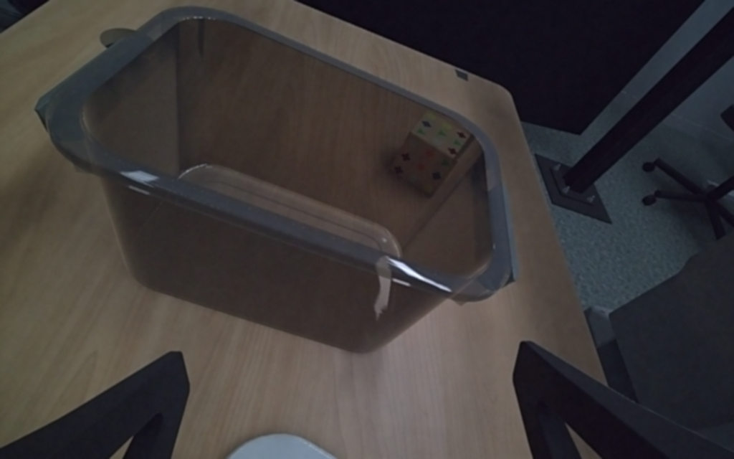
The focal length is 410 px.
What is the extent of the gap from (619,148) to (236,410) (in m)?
1.77

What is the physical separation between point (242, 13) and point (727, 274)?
0.65 m

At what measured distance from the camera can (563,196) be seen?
5.676ft

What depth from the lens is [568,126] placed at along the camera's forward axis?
68.39 inches

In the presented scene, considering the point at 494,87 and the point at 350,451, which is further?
the point at 494,87

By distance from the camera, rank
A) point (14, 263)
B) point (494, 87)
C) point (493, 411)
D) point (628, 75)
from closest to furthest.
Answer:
point (14, 263) → point (493, 411) → point (494, 87) → point (628, 75)

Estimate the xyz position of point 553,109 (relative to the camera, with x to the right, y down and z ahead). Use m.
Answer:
(0.759, -0.490, 1.660)

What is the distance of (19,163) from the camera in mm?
296

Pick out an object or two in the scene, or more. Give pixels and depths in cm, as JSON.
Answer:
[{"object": "clear plastic storage box", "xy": [316, 238], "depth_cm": 18.4}]

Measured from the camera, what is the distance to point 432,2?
135.0 cm

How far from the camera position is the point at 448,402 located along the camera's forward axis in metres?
0.30

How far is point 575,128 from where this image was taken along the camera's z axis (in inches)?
68.98

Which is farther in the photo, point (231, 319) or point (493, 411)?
point (493, 411)

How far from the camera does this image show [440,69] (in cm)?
65.3

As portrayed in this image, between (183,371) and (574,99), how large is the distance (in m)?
1.84

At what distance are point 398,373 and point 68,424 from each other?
0.834 ft

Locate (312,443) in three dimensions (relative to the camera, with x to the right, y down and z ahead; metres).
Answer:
(-0.033, 0.127, 0.242)

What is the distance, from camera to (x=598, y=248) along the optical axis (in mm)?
1595
